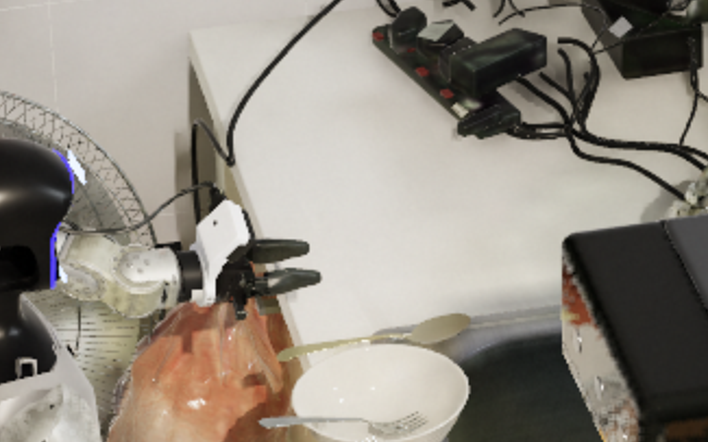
depth of the black power strip @ (412, 51)
(Unit: m) 4.84 meters.
depth of the surface at (327, 268)
(Unit: m) 4.50 meters.
depth of the surface at (382, 197)
(Unit: m) 4.62 meters.
depth of the surface at (635, 70)
(Unit: m) 4.81 meters.
depth of the surface at (580, 116)
(Unit: m) 4.73 meters.
depth of the surface at (552, 55)
(Unit: m) 4.87 meters.
